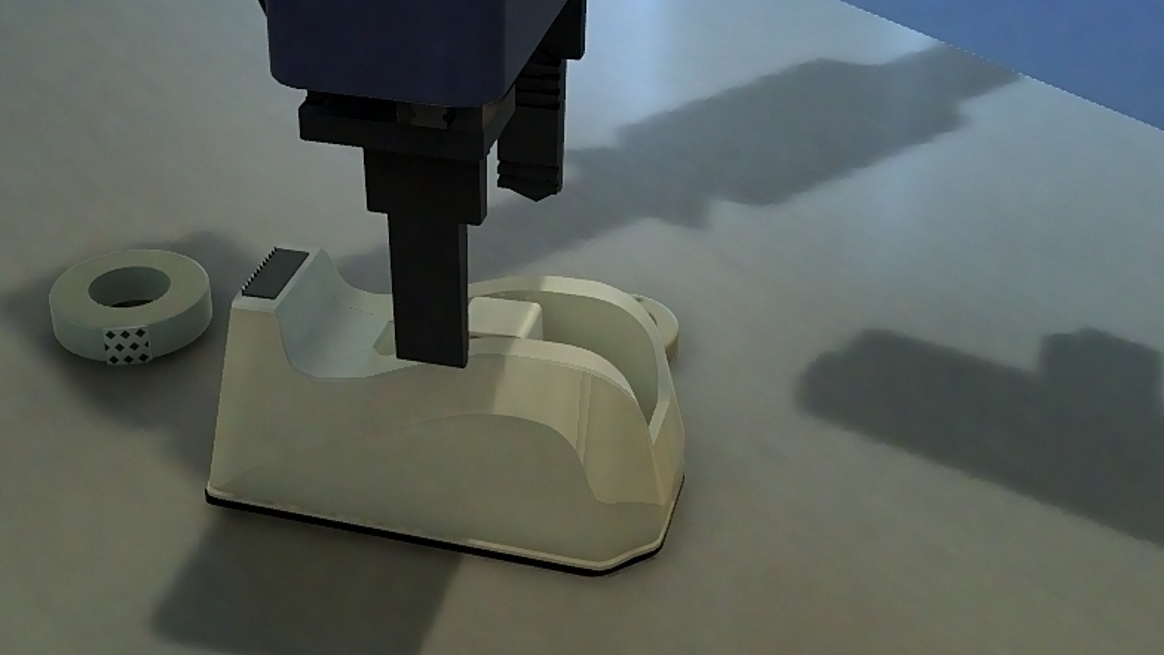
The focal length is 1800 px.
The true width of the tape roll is 4.6 centimeters.
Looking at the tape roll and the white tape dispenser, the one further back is the tape roll.
